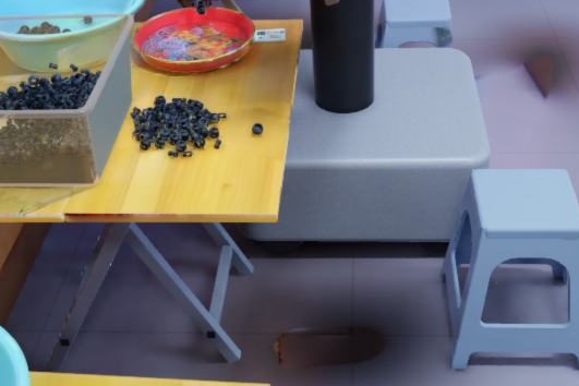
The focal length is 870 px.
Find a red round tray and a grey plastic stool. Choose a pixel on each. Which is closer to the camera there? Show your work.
Red round tray: at (227, 38), depth ≈ 160.7 cm
Grey plastic stool: at (426, 21), depth ≈ 209.2 cm
Compare the depths: 160.7 < 209.2
Closer: red round tray
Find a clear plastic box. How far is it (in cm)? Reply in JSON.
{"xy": [72, 145], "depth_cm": 118.8}
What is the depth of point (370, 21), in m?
1.737
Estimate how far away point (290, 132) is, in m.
1.770
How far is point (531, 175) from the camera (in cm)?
154.2
